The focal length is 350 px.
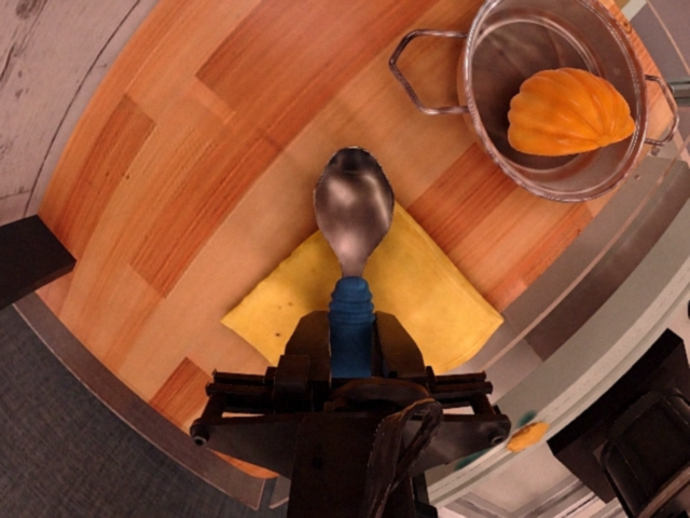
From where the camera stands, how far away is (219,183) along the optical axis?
0.156 meters

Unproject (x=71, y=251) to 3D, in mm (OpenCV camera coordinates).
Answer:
(-170, -4, 170)

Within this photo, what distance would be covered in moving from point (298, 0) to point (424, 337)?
0.174 m

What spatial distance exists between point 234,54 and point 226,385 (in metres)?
0.141

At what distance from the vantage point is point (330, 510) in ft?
0.200

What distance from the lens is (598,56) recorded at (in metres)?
0.121

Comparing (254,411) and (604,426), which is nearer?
(254,411)

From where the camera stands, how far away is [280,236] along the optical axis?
16.4 cm

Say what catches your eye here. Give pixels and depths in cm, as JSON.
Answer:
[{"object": "orange food", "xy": [581, 118], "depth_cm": 9.9}, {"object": "spoon", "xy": [342, 186], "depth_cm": 13.5}]

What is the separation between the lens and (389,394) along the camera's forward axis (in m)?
0.097

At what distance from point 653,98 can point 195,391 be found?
33.3 centimetres

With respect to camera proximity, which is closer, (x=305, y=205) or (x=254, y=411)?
(x=254, y=411)

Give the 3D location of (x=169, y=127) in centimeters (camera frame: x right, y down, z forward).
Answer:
(-8.6, -6.4, 14.8)

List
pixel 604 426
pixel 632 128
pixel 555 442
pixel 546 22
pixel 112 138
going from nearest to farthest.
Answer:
pixel 632 128 → pixel 546 22 → pixel 112 138 → pixel 604 426 → pixel 555 442

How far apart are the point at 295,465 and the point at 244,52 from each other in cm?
16.2

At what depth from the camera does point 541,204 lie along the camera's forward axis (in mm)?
154

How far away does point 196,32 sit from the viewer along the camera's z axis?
0.133 meters

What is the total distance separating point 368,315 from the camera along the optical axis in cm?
14.0
